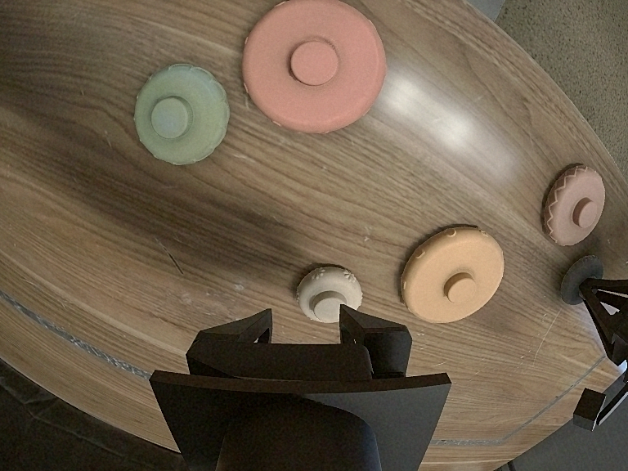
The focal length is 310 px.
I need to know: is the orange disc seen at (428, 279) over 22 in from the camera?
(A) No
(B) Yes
A
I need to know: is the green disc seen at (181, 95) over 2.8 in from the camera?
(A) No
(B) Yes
B
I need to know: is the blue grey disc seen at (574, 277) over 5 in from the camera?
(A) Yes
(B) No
A
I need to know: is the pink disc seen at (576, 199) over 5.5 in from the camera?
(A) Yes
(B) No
A
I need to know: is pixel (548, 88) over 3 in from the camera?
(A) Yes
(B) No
A
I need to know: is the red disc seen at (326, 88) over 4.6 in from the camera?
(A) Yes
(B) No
A
